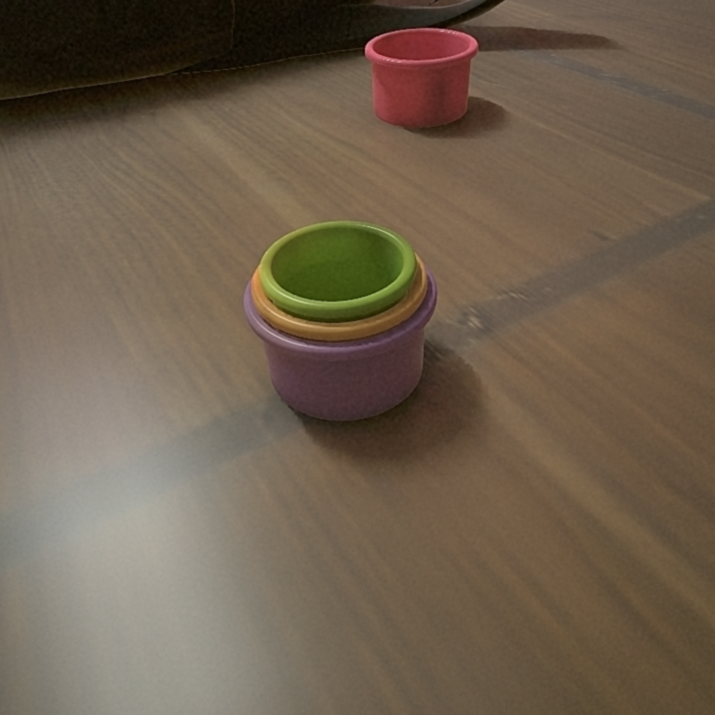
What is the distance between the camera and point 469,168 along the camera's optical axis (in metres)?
0.344

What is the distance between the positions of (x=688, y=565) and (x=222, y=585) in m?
0.124

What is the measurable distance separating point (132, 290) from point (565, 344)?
0.180 meters

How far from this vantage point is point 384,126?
39.3 centimetres

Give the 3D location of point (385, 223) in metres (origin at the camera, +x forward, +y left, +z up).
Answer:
(0.306, -0.014, 0.064)

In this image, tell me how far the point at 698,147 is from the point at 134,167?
316 millimetres

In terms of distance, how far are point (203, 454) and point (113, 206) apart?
0.611 feet

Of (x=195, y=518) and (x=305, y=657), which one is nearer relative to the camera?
(x=305, y=657)

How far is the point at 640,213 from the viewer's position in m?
0.301

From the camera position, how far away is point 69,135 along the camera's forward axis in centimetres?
40.6

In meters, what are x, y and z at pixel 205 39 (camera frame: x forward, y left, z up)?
(0.454, 0.109, 0.227)

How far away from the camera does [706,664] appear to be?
150 millimetres

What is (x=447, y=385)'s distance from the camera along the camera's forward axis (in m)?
0.222

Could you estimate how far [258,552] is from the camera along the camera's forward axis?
177mm

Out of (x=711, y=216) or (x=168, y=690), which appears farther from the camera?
(x=711, y=216)

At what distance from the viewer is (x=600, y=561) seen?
170mm

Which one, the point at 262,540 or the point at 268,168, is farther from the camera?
the point at 268,168

